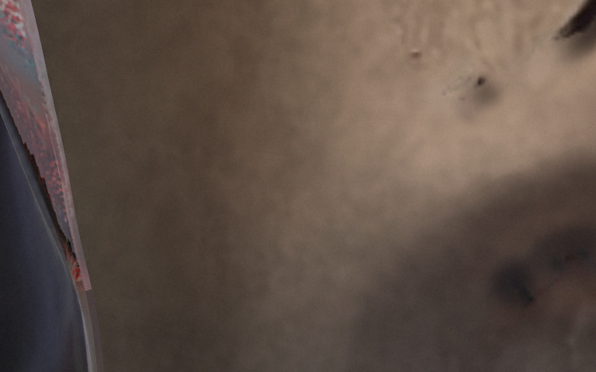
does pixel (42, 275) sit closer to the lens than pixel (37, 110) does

no

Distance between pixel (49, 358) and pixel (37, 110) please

~179 mm

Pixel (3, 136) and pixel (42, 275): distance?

~86 mm

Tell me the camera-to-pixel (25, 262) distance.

~403 mm

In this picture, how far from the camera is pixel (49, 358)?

~383 mm

